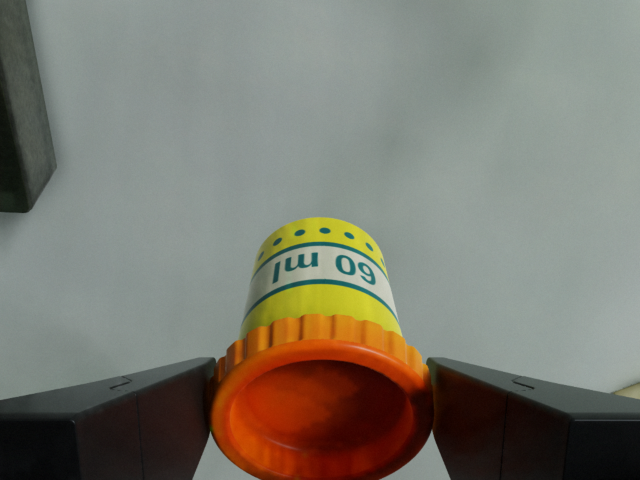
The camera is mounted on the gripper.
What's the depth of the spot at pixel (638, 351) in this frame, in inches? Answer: 12.8 in.
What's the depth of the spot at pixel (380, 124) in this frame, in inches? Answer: 10.0 in.
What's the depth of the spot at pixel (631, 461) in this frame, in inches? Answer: 3.6 in.
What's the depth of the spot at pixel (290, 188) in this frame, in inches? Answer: 10.6 in.
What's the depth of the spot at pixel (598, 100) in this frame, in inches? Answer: 9.8 in.
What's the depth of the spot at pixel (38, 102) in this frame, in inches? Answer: 9.4 in.
